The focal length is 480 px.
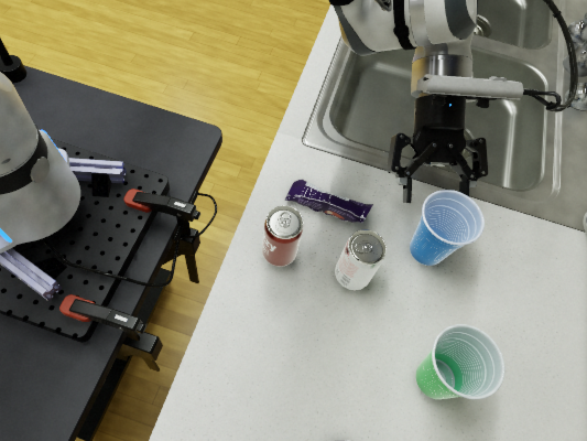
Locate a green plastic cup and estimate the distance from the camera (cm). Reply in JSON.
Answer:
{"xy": [465, 376], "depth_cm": 67.3}

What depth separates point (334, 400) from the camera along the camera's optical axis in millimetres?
672

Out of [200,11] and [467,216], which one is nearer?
[467,216]

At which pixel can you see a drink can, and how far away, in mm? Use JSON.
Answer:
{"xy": [286, 218], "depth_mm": 685}

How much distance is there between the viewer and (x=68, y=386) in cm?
66.3

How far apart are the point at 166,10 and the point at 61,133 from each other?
164.9 cm

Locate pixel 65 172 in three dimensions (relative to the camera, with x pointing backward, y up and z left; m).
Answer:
(-0.698, 0.070, 0.333)

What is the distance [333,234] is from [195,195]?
24.9 cm

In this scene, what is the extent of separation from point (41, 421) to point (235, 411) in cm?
25.8

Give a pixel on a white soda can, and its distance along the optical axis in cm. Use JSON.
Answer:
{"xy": [360, 253], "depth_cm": 67.2}

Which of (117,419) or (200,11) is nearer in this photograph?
(117,419)

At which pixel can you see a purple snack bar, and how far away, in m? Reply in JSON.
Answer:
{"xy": [341, 205], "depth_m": 0.794}

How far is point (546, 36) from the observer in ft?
3.673

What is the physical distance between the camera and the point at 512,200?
867 mm

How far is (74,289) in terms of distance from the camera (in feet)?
2.307

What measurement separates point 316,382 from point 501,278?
0.352 meters

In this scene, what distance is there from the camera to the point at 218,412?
0.648 metres

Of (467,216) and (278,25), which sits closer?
(467,216)

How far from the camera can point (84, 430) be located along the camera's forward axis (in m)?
1.306

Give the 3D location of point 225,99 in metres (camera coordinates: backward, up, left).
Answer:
(-2.044, 0.512, 0.290)

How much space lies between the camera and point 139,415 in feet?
4.664

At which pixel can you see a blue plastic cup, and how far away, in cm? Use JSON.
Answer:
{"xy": [444, 216], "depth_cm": 76.7}
